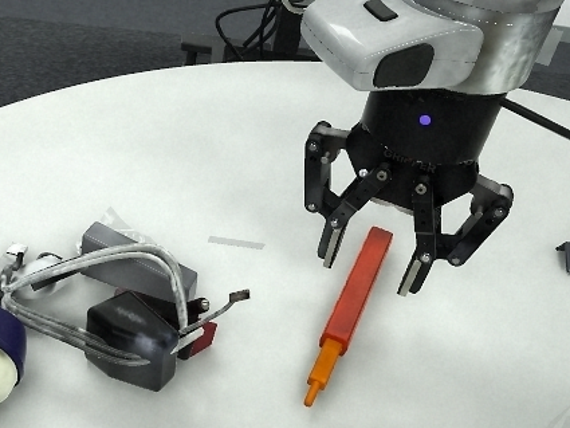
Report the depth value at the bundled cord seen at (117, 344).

The depth is 17 inches.

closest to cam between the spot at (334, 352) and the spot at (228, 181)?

Pretty sure it's the spot at (334, 352).

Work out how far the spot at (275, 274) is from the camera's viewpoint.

Depth: 23 inches.

